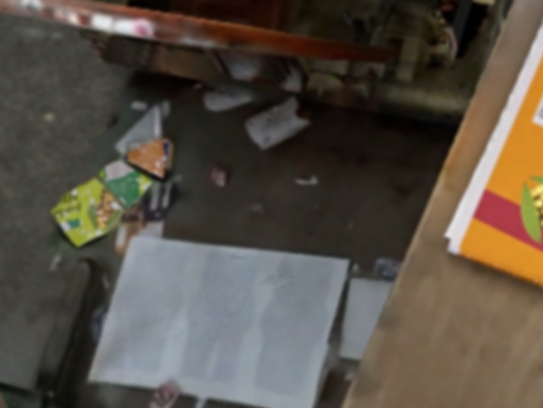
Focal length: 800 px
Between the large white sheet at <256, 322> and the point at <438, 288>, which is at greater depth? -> large white sheet at <256, 322>
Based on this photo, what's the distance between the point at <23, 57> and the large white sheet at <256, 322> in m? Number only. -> 0.90
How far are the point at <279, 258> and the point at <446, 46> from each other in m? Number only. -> 0.51
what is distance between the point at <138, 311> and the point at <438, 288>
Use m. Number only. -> 0.99
